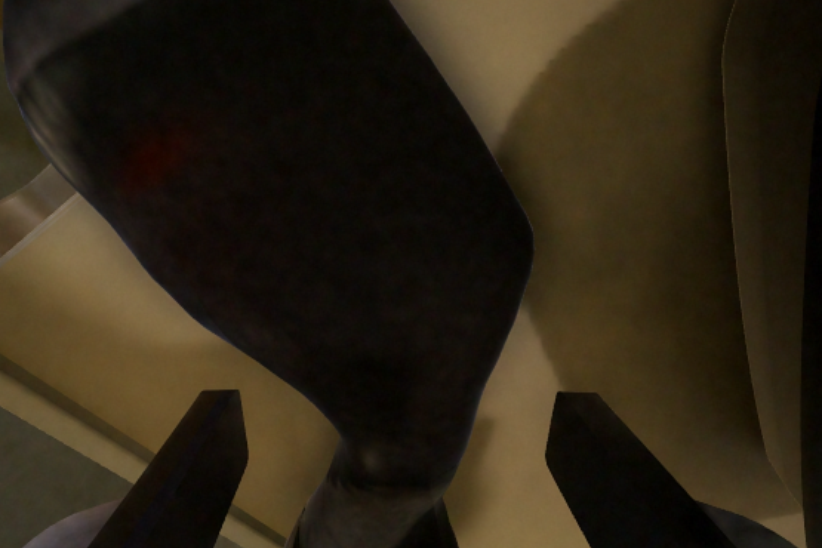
Moving straight along its axis, the tool tip reaches the level of the point at x=110, y=276 after 0.7 inches.
To face the point at x=110, y=276 head-on, the hand should translate 3.2 inches to the left and 1.1 inches up.
